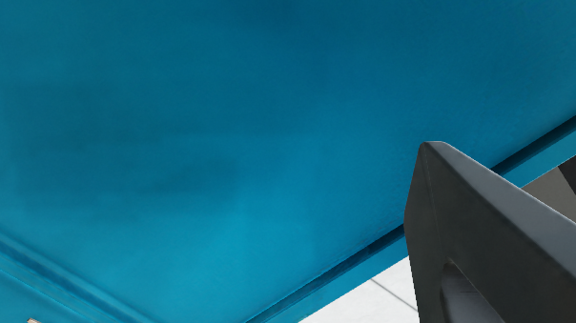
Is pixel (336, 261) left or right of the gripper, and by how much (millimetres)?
30 millimetres right to line up with pixel (336, 261).
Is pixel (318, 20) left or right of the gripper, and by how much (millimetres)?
21 millimetres right to line up with pixel (318, 20).
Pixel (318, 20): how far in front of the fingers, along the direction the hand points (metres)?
I'd say 0.026 metres.
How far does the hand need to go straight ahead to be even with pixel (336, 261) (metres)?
0.026 metres along the approach axis.
